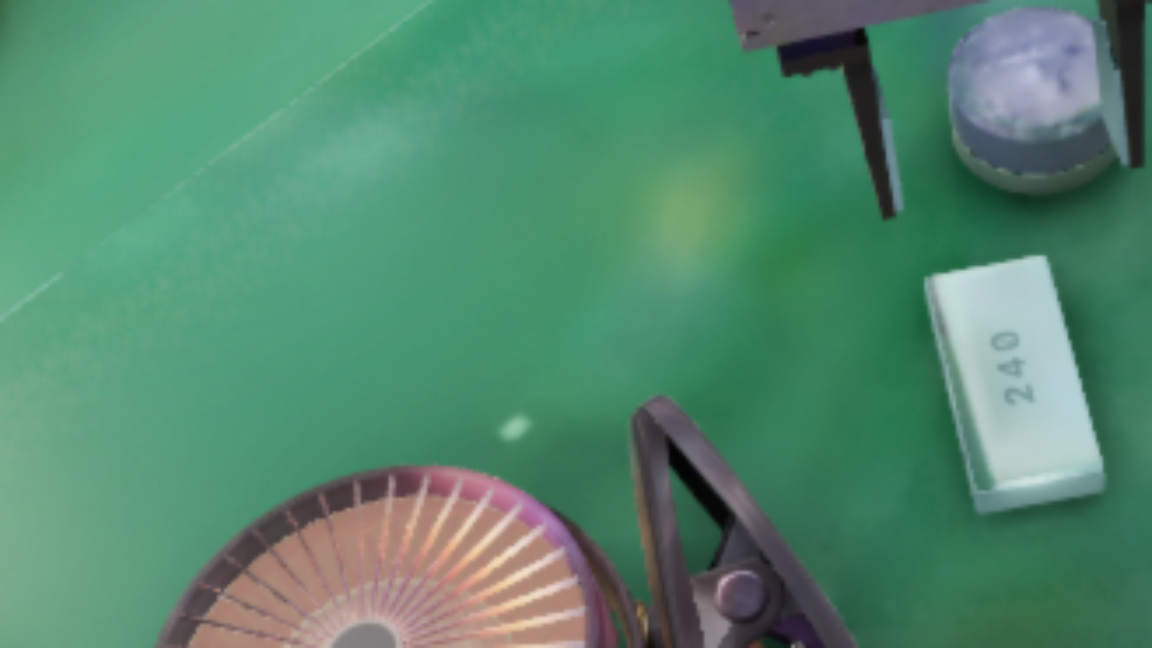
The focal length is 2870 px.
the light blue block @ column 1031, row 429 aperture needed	44mm
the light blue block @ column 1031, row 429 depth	949mm
